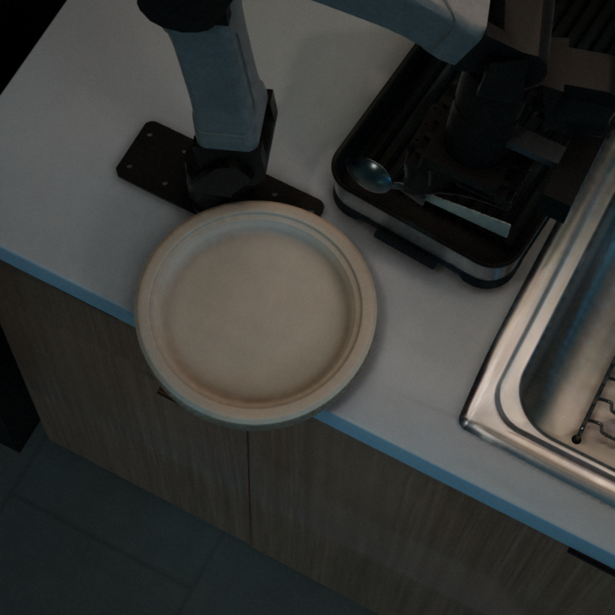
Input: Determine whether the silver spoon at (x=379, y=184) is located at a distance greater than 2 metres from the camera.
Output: no
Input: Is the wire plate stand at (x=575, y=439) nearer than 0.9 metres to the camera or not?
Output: no
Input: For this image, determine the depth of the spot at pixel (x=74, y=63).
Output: 1.54 metres
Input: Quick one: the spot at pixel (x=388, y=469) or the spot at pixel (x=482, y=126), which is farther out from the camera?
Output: the spot at pixel (x=388, y=469)
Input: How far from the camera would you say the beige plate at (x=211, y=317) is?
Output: 1.41 metres
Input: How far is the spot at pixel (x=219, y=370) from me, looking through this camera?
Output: 1.39 metres
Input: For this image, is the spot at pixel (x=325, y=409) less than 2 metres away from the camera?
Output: yes
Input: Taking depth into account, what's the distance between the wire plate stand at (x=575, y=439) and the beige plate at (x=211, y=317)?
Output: 0.39 metres
